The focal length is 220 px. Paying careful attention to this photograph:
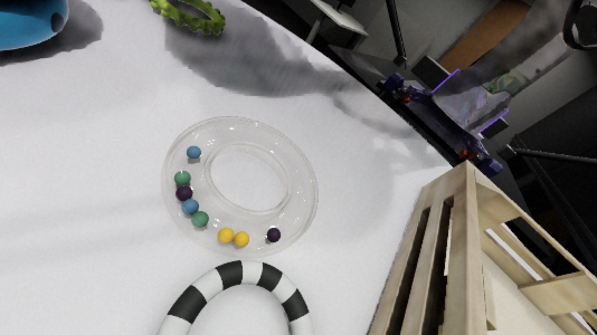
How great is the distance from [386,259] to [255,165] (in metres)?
0.110

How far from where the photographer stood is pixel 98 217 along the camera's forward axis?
0.090 metres

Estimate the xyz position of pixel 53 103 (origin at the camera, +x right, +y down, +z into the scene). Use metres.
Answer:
(-0.116, -0.031, 0.106)

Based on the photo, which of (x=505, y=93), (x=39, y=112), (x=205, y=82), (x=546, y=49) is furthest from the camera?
(x=505, y=93)

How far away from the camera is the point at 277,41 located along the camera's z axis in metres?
0.293

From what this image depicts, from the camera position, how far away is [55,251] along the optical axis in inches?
3.10

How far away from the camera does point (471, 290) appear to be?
9.1 centimetres

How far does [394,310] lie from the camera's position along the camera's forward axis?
11.7 centimetres

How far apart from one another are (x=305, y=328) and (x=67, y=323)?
0.080 m

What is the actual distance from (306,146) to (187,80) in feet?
0.338

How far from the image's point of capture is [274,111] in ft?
0.631

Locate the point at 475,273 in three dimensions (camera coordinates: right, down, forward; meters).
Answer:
(0.080, 0.047, 0.100)

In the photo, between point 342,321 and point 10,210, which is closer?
point 10,210

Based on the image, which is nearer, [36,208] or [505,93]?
[36,208]

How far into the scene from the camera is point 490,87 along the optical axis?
0.453 meters

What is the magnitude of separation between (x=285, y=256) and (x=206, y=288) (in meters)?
0.044

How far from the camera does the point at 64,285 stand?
0.075 meters
